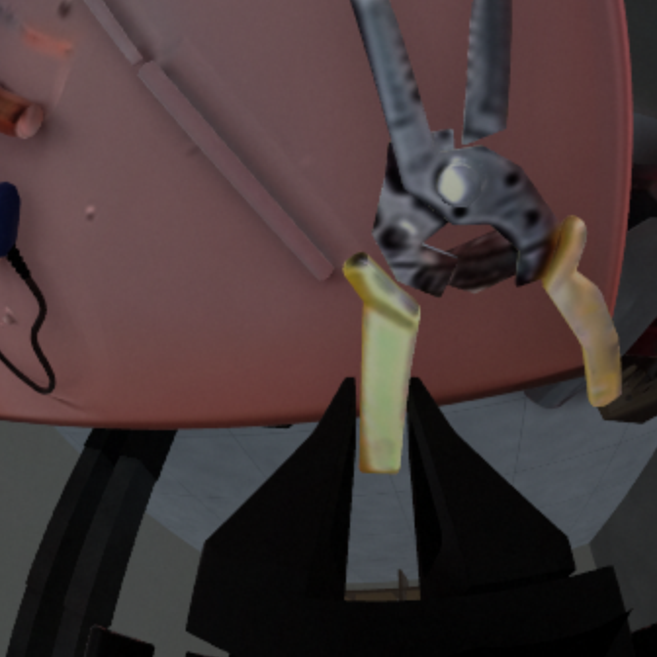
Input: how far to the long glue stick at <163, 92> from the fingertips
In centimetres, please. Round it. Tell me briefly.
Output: It measures 12 cm.
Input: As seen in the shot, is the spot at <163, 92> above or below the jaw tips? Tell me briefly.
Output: The spot at <163, 92> appears above the jaw tips in the shot.
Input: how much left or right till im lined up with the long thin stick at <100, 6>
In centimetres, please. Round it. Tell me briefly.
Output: Close to 9 cm left.
